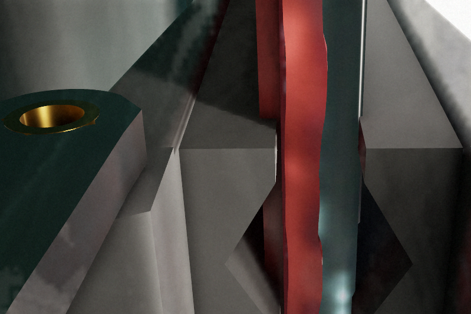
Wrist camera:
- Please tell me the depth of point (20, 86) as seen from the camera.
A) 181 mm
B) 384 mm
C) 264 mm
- A)
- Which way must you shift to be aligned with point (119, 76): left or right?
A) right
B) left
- B)
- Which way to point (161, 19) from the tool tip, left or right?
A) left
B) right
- A)
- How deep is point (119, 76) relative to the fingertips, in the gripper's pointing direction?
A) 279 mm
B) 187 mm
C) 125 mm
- C)
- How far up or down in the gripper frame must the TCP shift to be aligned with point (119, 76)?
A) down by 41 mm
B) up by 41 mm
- A)
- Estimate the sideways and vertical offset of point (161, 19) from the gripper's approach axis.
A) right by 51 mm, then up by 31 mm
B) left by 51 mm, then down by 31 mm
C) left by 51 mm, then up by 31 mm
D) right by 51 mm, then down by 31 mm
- B)
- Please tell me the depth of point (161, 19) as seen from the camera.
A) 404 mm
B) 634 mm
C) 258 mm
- C)
